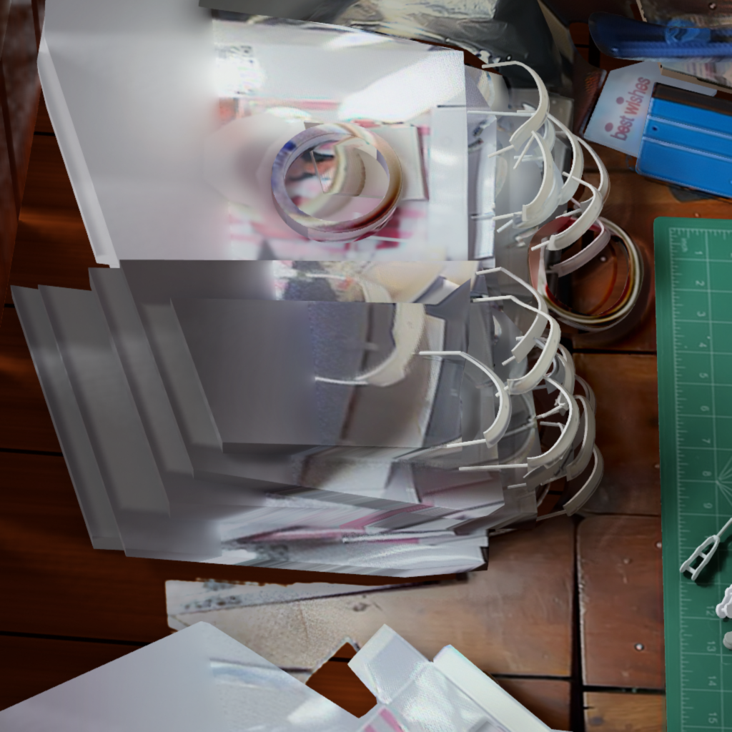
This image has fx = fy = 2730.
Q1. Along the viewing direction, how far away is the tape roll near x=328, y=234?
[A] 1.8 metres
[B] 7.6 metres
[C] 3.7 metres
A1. A

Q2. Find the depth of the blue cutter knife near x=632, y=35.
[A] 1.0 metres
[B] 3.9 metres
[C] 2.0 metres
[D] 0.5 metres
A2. C

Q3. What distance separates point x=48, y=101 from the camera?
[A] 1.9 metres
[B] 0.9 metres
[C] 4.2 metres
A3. A

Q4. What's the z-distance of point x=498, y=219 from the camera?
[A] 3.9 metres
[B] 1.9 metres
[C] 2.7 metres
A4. B

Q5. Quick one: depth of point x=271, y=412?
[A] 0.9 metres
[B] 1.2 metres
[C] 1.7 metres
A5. C

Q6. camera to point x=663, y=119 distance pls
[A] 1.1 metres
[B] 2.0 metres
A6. B

